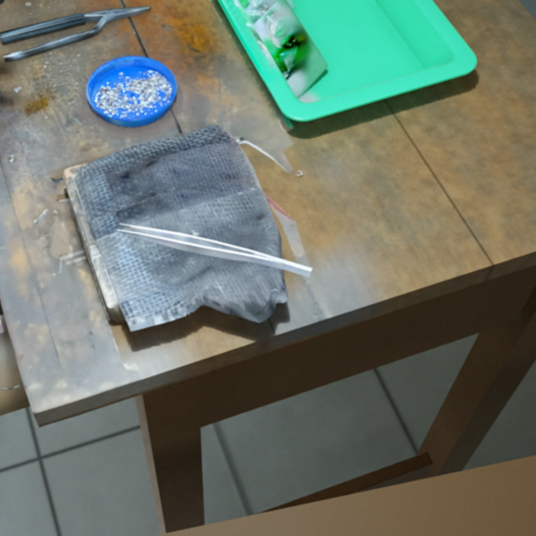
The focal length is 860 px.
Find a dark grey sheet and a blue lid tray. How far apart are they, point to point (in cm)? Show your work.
Dark grey sheet: pixel (189, 188), depth ≈ 68.3 cm
Blue lid tray: pixel (136, 64), depth ≈ 81.5 cm
Difference in the image plane ≈ 14.7 cm
Depth difference = 81.5 - 68.3 = 13.2 cm
Straight-line distance = √(difference in the image plane² + depth difference²) = √(14.7² + 13.2²) = 19.8 cm
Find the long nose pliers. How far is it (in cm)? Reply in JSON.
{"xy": [86, 17], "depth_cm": 84.6}
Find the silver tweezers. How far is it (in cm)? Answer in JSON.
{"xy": [228, 254], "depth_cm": 64.3}
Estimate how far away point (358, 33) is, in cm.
83.6
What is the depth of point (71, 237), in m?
0.713
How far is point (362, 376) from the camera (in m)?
1.582
